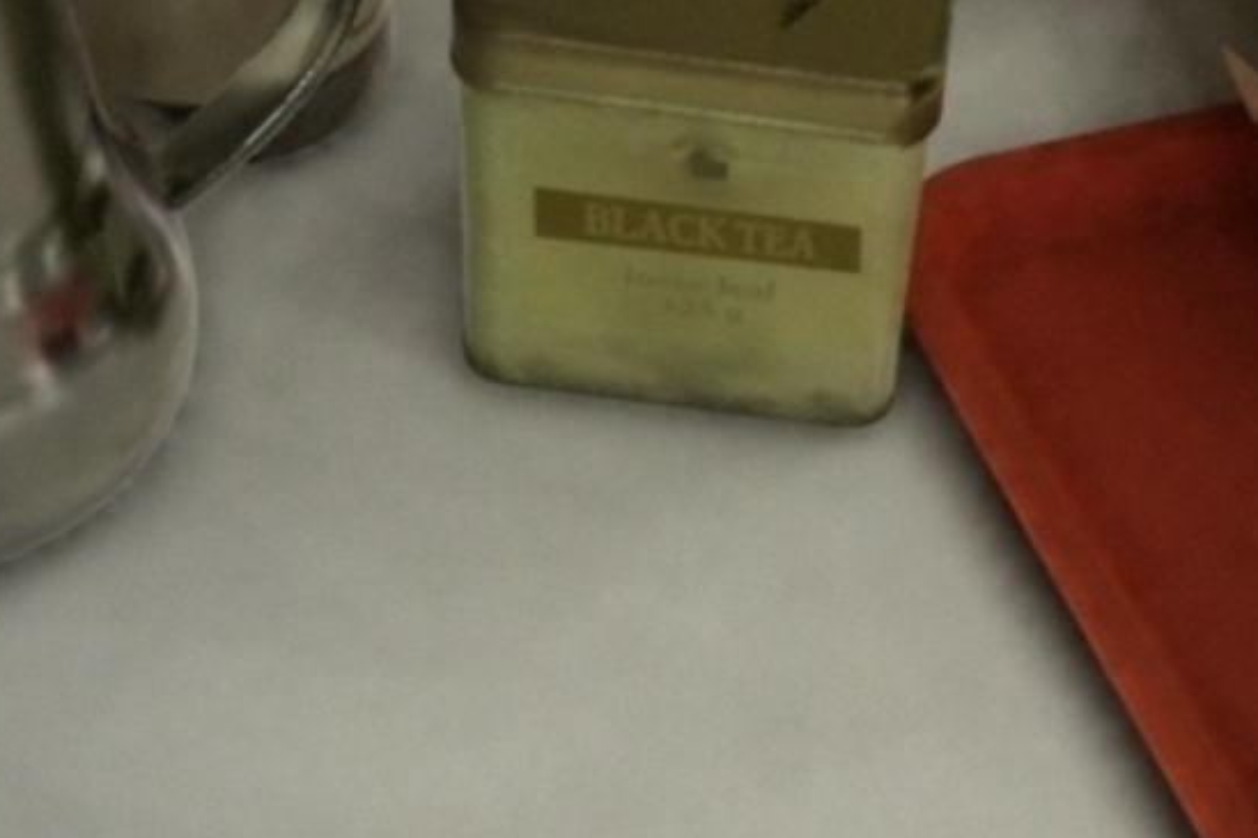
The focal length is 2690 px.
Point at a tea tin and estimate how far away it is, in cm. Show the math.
Location: (588, 260)
Opposite edges: (463, 232), (906, 284)
Size in pixels = sqrt((906 - 463)^2 + (284 - 232)^2) = 446 px
Actual size ≈ 8.2 cm
Distance = focal length * actual size / size in pixels = 2690 * 8.2 / 446 = 49.5 cm
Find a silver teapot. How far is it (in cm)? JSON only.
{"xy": [17, 297], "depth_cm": 44.5}
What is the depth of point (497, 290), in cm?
50.2
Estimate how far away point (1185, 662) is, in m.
0.490
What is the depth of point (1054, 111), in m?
0.592
